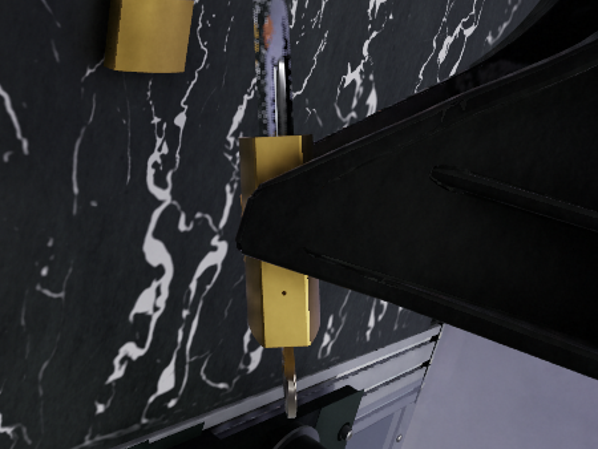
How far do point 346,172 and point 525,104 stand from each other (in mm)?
33

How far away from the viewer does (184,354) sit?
0.396 meters

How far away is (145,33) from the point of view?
0.272 m

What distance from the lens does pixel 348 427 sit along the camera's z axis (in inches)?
22.07

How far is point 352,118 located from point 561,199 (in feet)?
1.067

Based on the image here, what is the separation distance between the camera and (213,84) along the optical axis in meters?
0.333

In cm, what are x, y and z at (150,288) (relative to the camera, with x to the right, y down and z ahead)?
(-7.5, 3.3, 35.3)

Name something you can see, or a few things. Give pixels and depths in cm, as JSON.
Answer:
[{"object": "brass padlock", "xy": [132, 40], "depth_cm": 27.0}]

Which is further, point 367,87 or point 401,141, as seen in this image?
point 367,87

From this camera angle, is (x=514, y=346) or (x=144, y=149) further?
(x=144, y=149)

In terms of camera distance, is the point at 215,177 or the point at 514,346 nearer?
the point at 514,346

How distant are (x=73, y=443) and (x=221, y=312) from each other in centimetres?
10.7

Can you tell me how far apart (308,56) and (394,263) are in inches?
10.95

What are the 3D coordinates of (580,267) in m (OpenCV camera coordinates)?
(0.049, 0.007, 0.124)

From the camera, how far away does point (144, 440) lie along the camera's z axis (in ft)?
1.329

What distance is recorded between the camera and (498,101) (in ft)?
0.384

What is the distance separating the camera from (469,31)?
1.715 ft

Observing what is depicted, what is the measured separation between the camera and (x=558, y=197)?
123 millimetres
